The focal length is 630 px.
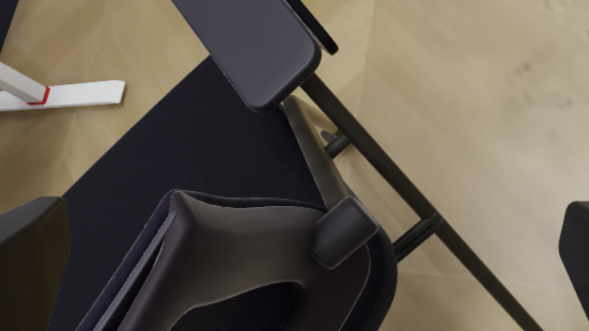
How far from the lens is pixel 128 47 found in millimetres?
1596

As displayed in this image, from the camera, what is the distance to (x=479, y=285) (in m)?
1.00

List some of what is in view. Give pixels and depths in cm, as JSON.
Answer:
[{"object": "black chair", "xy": [261, 226], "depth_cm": 37.1}]

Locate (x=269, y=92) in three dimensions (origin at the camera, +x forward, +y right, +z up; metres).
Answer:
(0.439, -0.019, 0.052)

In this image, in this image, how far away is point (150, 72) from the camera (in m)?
1.53

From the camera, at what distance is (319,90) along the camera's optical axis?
0.55 metres

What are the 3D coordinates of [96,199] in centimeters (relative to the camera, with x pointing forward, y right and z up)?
(76.7, -24.9, -4.1)

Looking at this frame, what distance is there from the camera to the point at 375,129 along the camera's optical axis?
118.0 cm

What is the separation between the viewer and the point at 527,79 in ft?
3.54

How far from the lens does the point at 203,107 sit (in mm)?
736

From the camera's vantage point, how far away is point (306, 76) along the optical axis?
0.44 m

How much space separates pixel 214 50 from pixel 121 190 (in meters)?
0.33
